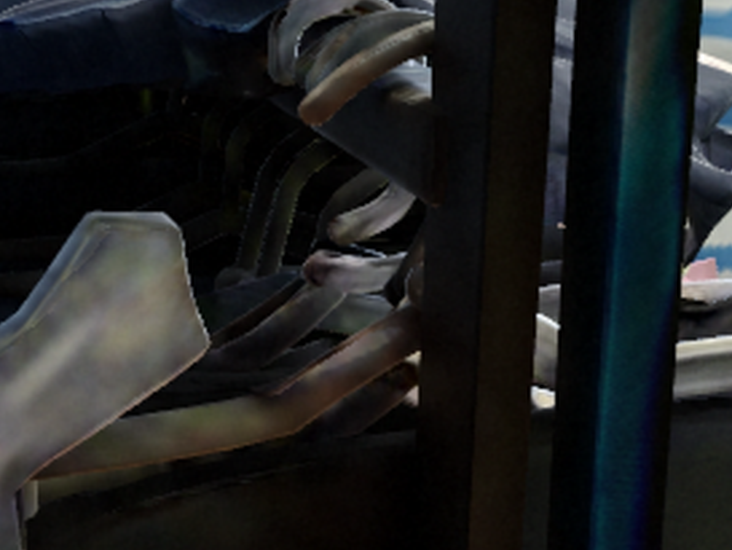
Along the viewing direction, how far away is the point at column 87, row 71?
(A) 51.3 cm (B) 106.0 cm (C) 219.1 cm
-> A
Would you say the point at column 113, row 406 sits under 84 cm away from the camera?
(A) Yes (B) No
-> A
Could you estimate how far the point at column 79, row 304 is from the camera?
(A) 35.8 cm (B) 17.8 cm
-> A
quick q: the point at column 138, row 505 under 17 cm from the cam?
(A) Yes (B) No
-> B
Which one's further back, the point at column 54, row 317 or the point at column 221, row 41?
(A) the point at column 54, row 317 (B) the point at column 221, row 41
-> B
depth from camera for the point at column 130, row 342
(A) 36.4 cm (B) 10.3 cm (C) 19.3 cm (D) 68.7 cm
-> A
